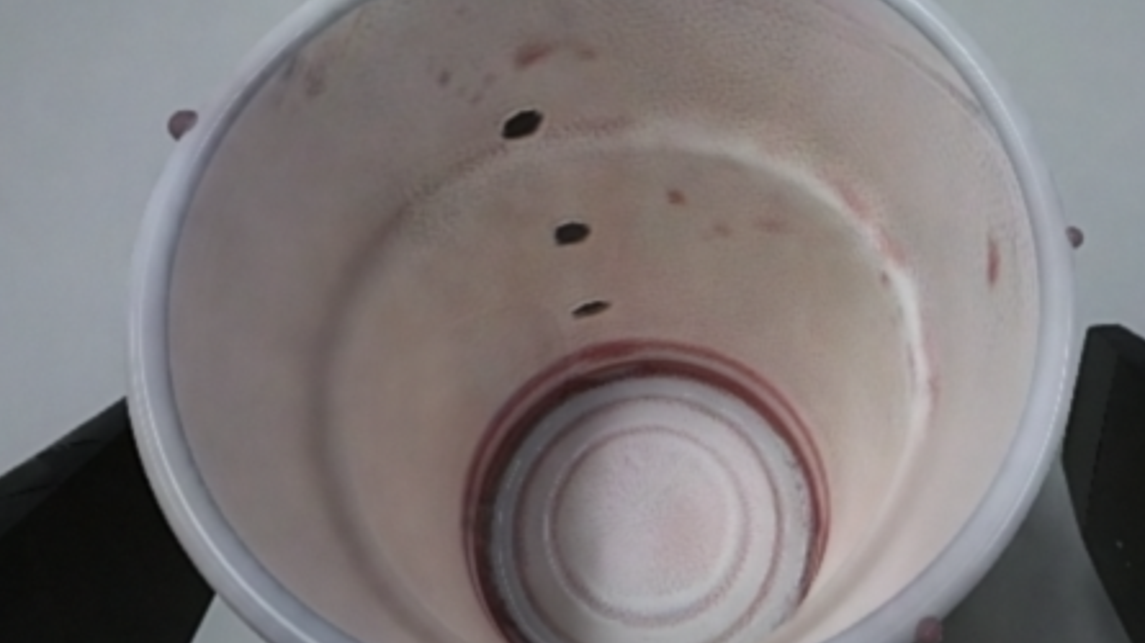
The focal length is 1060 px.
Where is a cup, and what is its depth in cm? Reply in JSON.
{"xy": [659, 297], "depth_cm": 14.7}
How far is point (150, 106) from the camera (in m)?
0.198
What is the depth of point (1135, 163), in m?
0.199
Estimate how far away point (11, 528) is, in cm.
8.3
